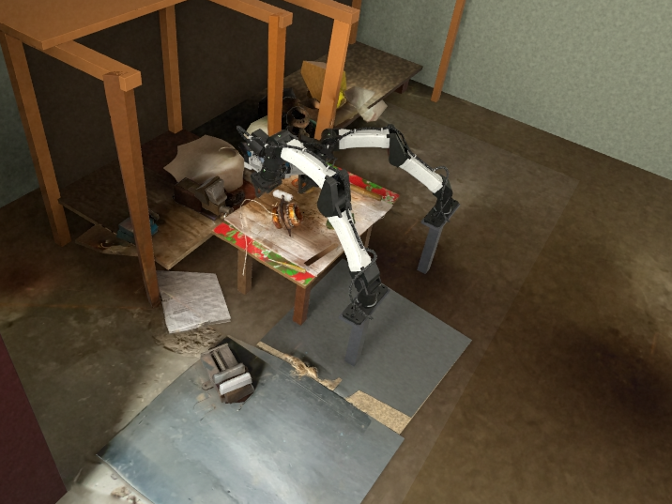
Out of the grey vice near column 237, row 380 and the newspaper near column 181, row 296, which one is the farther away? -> the newspaper
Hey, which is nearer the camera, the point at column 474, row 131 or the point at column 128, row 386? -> the point at column 128, row 386
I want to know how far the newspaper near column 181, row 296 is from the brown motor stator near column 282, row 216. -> 1.8 feet
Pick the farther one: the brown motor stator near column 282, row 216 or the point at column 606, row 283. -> the point at column 606, row 283
